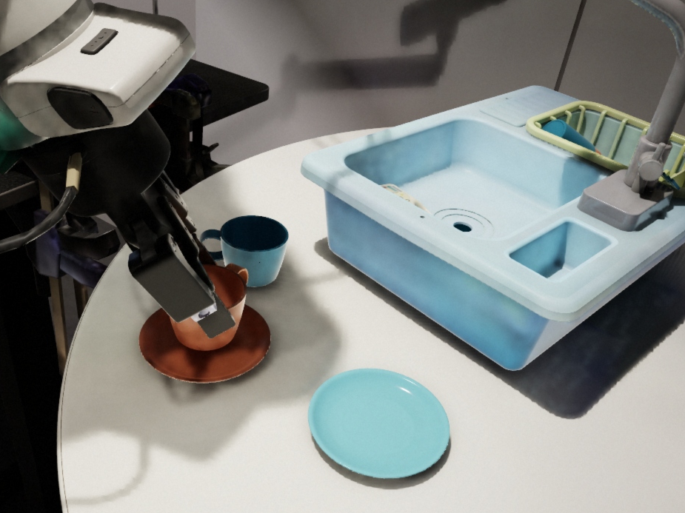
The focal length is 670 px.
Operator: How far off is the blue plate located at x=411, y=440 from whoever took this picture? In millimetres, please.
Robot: I'd say 454 mm.
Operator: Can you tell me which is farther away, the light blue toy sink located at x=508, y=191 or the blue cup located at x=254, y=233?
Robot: The light blue toy sink is farther.
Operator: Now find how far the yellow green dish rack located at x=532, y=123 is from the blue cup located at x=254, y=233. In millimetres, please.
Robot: It's about 306 mm.
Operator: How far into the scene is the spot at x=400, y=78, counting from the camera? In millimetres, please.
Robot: Roughly 1537 mm from the viewpoint.
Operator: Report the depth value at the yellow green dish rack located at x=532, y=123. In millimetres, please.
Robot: The depth is 684 mm.
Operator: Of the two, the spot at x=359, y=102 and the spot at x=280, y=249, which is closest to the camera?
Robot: The spot at x=280, y=249.
